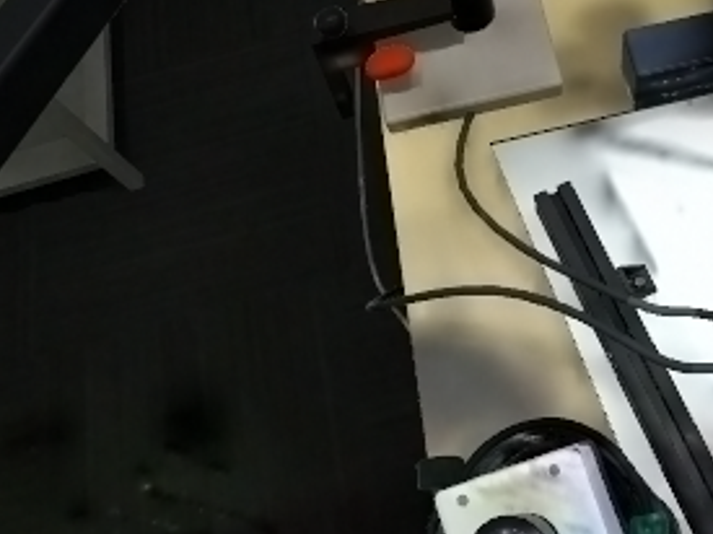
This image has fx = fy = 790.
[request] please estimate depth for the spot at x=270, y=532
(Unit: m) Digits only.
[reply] 1.37
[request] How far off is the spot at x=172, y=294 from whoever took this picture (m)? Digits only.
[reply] 1.59
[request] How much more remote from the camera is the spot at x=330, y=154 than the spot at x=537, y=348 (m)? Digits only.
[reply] 1.13
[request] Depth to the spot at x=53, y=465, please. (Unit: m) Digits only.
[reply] 1.52
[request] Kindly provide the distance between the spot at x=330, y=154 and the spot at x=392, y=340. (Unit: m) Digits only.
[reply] 0.42
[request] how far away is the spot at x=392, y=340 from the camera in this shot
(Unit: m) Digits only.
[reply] 1.43
